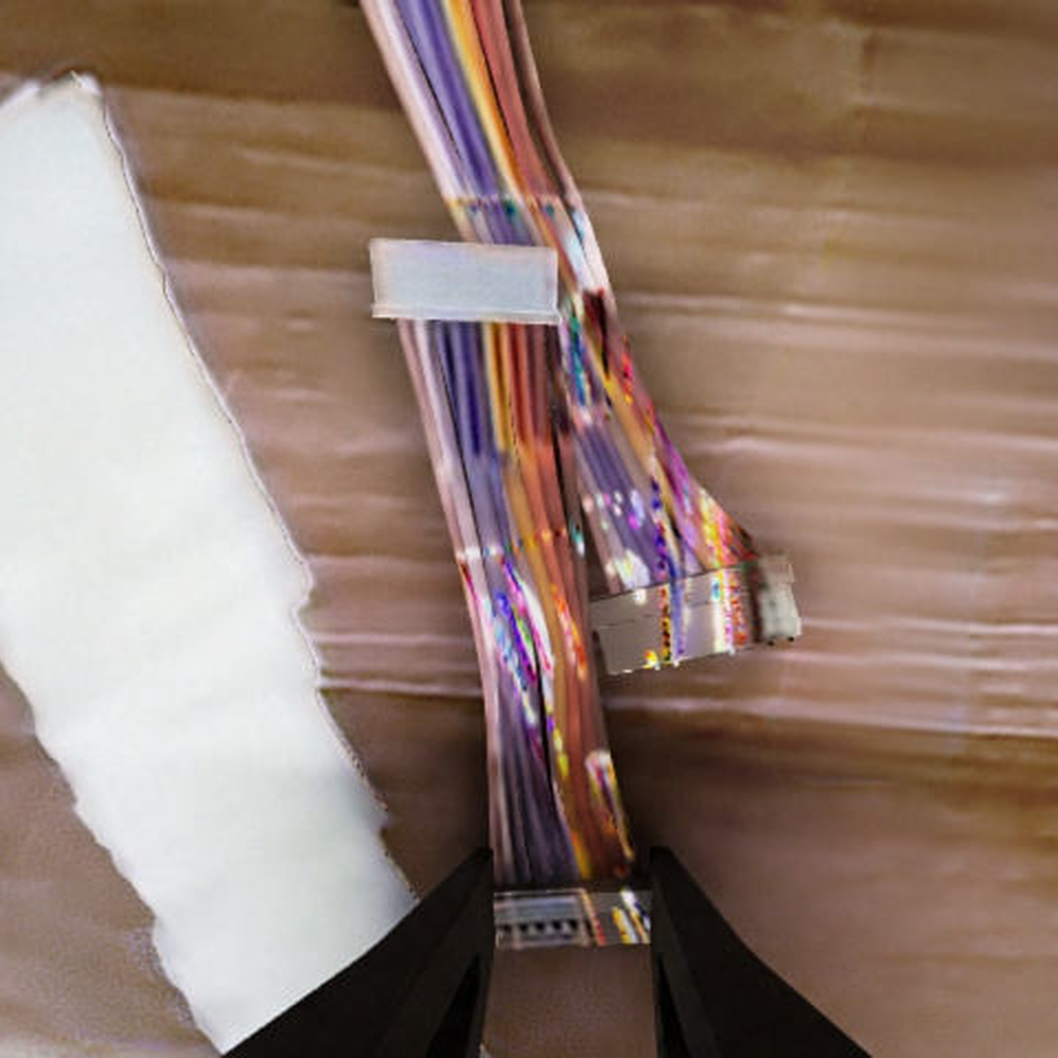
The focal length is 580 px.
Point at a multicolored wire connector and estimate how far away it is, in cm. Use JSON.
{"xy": [514, 364], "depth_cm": 7.7}
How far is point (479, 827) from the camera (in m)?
0.098
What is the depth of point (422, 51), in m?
0.072
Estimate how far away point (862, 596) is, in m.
0.090
